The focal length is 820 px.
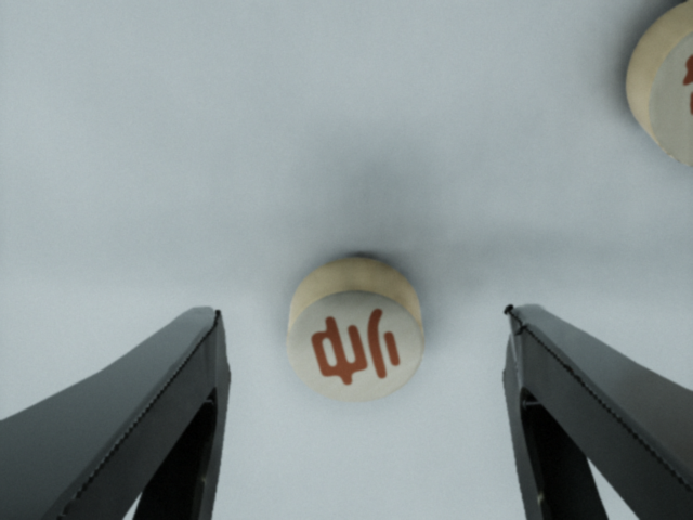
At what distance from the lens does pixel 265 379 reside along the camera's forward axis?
0.166 meters

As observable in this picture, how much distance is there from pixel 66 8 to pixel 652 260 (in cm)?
11.1

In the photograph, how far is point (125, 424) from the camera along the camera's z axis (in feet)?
0.244

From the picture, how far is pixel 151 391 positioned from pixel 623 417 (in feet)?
0.151

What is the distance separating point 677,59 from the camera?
0.397 feet

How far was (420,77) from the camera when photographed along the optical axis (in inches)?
5.35

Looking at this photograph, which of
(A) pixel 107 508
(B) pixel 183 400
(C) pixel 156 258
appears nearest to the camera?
(A) pixel 107 508

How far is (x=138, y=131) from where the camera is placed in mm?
141

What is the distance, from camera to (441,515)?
0.607ft

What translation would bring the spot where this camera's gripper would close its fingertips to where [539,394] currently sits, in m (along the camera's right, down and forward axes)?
(0.021, 0.005, -0.021)

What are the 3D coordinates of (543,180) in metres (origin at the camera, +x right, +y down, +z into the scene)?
(0.035, -0.014, 0.145)

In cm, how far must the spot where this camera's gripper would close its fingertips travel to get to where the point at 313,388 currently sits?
3.0

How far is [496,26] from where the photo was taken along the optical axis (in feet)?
0.432

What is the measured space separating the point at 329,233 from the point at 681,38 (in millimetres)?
66

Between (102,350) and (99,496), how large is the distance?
101mm

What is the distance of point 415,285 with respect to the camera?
15.5 cm

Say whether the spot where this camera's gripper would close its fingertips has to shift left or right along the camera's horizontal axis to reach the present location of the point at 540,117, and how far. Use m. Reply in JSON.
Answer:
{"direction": "right", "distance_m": 0.030}

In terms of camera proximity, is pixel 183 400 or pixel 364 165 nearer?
pixel 183 400

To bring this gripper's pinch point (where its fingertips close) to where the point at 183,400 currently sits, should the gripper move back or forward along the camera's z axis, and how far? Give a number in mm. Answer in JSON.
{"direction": "back", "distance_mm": 32}

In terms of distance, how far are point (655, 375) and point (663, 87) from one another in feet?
0.177

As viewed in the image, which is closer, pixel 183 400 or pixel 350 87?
pixel 183 400

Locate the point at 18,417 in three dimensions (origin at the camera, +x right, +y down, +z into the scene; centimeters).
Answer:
(-3.0, 1.4, 7.6)

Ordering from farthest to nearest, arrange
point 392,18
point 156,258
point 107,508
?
point 156,258
point 392,18
point 107,508

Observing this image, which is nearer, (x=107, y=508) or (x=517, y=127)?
(x=107, y=508)

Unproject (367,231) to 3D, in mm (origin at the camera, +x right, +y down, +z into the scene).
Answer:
(4, -5, 150)

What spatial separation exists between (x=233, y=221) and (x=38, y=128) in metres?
0.037

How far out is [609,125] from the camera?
0.459 ft
